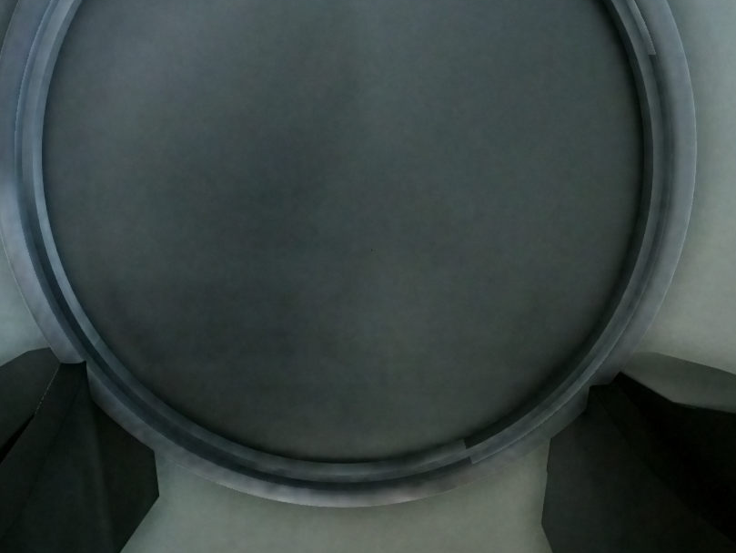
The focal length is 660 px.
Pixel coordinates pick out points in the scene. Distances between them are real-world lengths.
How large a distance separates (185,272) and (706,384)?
5.1 centimetres

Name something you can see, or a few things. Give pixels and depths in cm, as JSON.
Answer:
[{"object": "round container", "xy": [349, 144], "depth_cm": 6.0}]

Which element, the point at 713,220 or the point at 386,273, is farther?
the point at 713,220

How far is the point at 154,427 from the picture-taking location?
0.068 meters

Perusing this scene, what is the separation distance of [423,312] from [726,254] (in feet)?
0.174

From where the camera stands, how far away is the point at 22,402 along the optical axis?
0.207 feet

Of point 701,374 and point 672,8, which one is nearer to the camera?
point 701,374

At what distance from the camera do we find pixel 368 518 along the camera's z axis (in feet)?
0.353

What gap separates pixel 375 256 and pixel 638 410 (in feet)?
0.093

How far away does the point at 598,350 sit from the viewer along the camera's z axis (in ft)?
0.222

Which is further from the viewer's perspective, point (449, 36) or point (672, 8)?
point (672, 8)

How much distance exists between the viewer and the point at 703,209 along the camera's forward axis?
0.320 ft

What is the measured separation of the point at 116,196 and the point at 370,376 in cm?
3.1

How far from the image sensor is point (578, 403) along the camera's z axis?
0.068 meters

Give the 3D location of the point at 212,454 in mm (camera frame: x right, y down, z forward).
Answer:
(-17, 19, 71)

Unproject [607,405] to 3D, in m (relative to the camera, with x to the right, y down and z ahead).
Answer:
(0.022, 0.012, 0.064)

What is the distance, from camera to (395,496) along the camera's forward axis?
72 mm

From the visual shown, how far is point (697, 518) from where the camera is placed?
4.9cm
